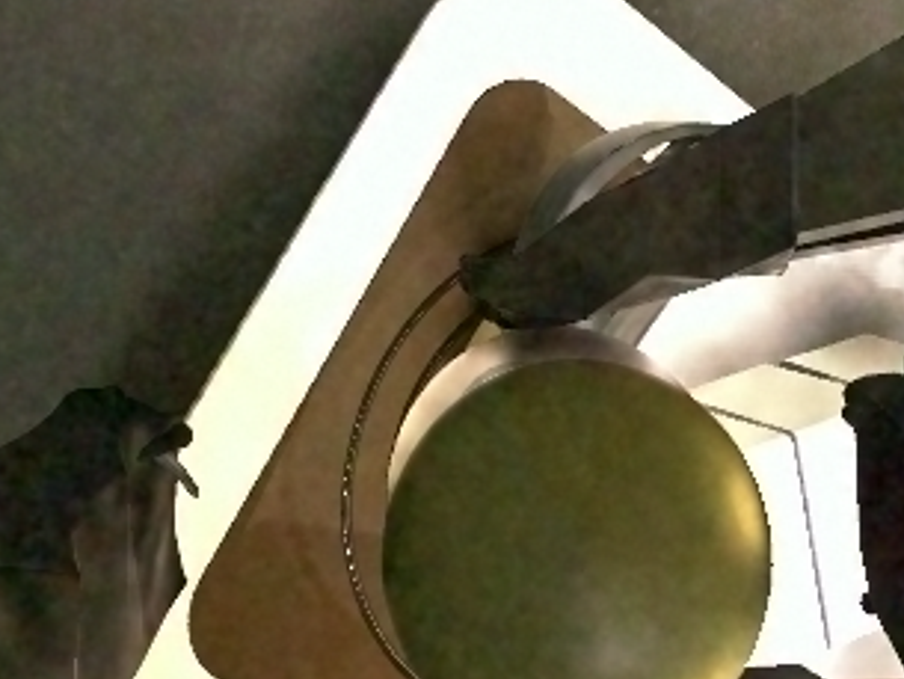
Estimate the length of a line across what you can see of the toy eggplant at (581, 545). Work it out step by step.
Actual size: about 2.3 cm
Edge pixels: (382, 545), (772, 545)
Apparent size = 772 - 382 = 390 px
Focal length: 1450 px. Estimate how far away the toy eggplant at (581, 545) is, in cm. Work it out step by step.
Distance = focal length * actual size / apparent size = 1450 * 2.3 / 390 = 8.6 cm
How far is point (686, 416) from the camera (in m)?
0.086
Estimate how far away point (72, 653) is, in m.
0.078
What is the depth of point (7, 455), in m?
0.090
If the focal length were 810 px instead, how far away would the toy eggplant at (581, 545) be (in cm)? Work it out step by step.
Distance = focal length * actual size / apparent size = 810 * 2.3 / 390 = 4.8 cm
